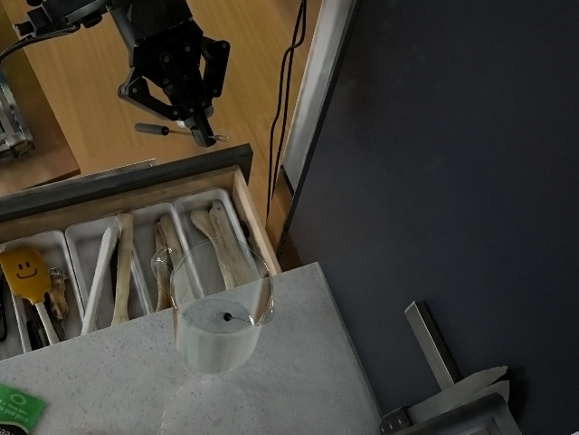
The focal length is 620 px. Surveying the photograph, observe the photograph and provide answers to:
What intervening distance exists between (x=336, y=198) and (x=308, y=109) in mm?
152

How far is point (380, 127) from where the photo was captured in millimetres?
649

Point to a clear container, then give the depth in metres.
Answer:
(206, 340), 0.713 metres

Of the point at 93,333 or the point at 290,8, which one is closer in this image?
the point at 93,333

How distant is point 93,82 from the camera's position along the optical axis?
84.76 inches

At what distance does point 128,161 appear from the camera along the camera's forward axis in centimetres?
202.7

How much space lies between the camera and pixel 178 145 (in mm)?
2083

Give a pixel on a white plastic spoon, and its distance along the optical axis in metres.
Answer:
(108, 241), 1.036 metres

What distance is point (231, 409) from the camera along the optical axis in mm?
841

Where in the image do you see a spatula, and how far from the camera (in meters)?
(23, 264), 1.008 meters

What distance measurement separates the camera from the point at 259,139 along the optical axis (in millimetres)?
2140

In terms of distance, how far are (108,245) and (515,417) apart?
708 millimetres

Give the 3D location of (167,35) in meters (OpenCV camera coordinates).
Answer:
(-0.119, -0.178, 0.610)

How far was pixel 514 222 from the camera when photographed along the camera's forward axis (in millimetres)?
480

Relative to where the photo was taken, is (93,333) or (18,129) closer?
(93,333)

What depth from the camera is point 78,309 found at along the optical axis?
1026 millimetres

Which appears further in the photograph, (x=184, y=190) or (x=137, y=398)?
(x=184, y=190)

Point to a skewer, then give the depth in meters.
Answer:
(145,128), 0.765 meters

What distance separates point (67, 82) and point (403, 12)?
1.826 m

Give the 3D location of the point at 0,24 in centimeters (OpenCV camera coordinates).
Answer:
(-59.8, -39.9, 128.6)

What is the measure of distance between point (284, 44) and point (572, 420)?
2059 millimetres
